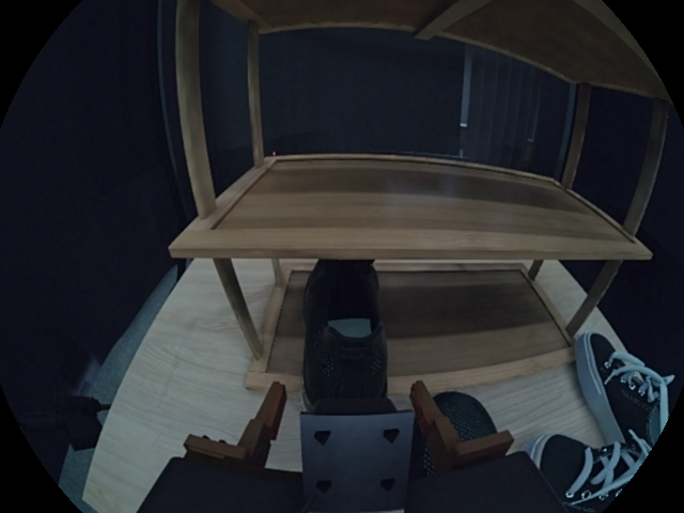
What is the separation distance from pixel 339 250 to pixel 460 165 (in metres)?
0.254

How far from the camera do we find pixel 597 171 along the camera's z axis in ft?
3.145

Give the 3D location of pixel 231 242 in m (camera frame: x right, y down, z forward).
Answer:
(-0.061, -0.008, 0.129)

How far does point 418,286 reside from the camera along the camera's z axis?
36.3 cm

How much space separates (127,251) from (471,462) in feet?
5.876

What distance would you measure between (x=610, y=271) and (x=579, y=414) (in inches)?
7.12

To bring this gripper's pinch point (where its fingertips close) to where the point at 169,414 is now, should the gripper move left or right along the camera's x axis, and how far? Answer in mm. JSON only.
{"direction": "left", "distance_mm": 195}

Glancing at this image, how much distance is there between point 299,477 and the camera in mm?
62

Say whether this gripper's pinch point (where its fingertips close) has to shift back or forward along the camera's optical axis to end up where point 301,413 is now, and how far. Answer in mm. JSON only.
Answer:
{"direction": "back", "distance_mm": 81}

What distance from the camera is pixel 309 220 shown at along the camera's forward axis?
157 mm

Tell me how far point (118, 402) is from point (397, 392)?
34.0cm

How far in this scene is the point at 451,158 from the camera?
1.573 m

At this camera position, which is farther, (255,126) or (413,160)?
(413,160)

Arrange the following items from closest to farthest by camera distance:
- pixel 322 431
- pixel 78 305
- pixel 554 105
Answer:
pixel 322 431 → pixel 78 305 → pixel 554 105

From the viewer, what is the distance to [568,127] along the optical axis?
0.889 m

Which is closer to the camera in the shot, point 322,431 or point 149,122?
point 322,431

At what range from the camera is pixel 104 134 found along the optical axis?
0.849 meters

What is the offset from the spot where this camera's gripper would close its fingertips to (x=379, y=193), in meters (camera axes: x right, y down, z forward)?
(0.027, -0.130, 0.064)

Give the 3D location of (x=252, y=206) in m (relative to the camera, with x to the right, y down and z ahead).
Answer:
(-0.067, -0.037, 0.178)

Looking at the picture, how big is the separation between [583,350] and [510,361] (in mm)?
117

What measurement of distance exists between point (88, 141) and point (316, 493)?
5.450 feet

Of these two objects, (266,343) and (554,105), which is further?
(554,105)

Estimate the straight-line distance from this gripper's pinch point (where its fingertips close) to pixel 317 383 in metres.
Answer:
0.046

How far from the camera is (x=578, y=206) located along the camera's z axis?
0.212m

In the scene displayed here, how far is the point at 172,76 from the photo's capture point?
1076mm

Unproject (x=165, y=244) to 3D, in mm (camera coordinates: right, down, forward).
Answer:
(-1337, -93, 1576)

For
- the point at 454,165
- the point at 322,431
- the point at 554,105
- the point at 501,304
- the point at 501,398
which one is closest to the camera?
the point at 322,431
